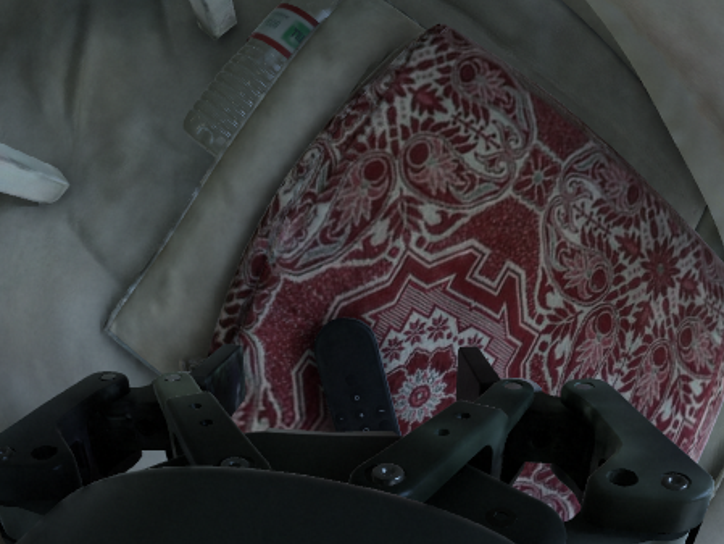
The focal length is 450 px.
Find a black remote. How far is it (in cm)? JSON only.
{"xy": [342, 383], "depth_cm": 24.6}
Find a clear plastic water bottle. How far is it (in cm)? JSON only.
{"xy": [239, 96], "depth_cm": 32.5}
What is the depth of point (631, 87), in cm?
46.8
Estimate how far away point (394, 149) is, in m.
0.287
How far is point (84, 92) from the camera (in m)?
0.366
